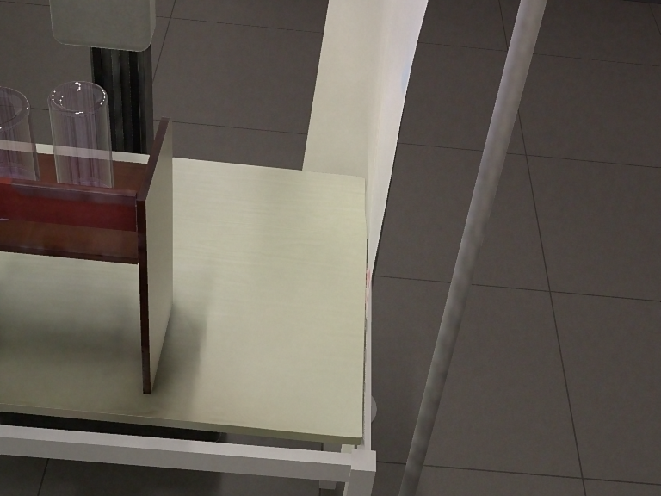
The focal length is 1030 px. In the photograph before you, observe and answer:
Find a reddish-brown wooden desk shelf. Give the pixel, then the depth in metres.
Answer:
(79, 216), 1.260 metres

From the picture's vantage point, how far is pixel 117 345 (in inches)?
61.34

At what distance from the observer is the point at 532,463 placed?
2380mm

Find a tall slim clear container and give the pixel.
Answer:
[74,150]

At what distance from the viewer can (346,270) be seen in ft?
5.651

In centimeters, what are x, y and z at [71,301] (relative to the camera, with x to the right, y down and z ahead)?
(-40.5, 8.4, 161.4)

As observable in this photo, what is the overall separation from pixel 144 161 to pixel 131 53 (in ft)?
0.698

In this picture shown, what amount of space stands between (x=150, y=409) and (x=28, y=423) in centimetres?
87.2

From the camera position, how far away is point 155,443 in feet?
4.784

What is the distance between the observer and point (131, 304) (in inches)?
63.85

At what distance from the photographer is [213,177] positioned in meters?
1.865

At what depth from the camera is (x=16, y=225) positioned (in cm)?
132.5

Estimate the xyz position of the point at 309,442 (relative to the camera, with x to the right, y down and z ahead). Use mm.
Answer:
(-48, 444, 2365)

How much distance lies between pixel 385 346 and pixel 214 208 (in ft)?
3.023

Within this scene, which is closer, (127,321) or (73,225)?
(73,225)

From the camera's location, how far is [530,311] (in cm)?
274.0

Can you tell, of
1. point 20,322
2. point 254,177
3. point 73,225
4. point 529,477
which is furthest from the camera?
point 529,477

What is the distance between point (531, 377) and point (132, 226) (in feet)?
5.054

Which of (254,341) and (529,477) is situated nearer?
(254,341)
